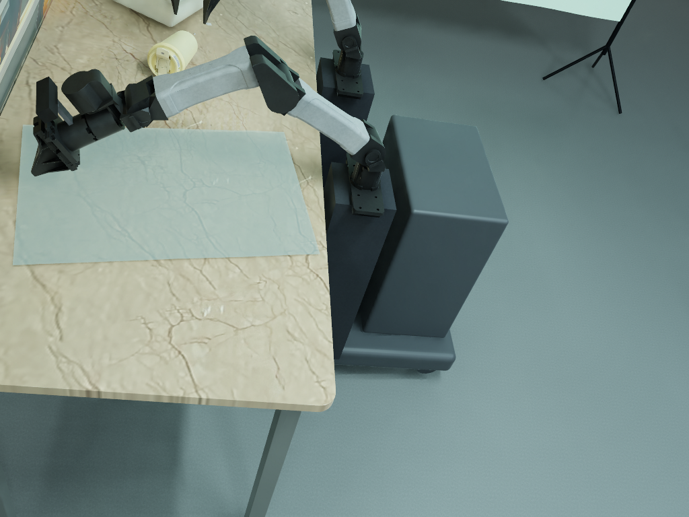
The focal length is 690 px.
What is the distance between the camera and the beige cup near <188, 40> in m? 1.7 m
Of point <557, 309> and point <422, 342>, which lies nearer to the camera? point <422, 342>
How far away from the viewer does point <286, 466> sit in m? 1.9 m
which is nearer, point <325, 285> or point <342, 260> point <325, 285>
